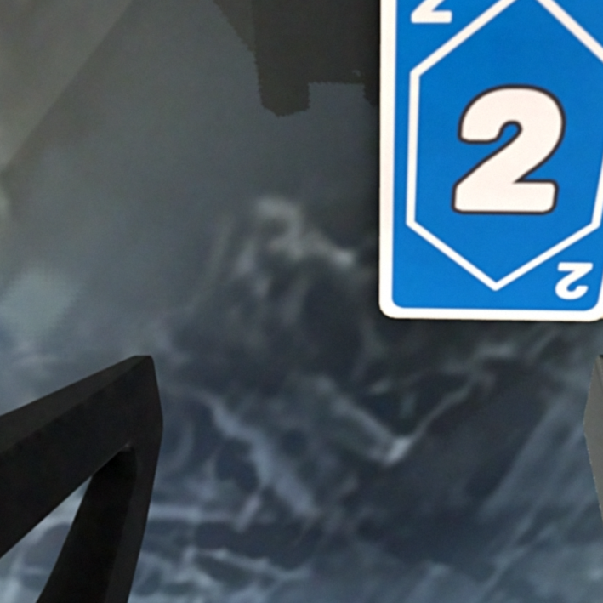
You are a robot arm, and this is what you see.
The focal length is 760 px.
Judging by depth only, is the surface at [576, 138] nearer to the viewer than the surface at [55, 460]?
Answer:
No.
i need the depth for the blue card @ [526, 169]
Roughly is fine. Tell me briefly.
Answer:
Maybe 16 cm.
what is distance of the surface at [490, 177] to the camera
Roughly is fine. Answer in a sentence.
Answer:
I'd estimate 16 cm.
